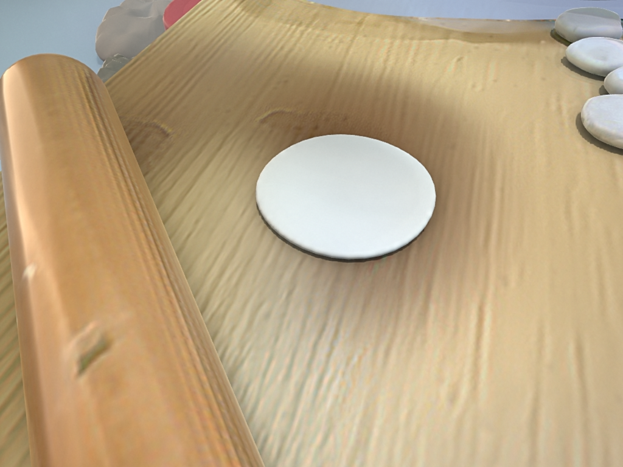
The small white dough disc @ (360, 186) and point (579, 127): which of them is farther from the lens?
That's point (579, 127).
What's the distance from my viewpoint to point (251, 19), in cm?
About 23.7 centimetres from the camera.
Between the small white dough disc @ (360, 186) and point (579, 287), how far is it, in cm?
Around 6.0 centimetres.
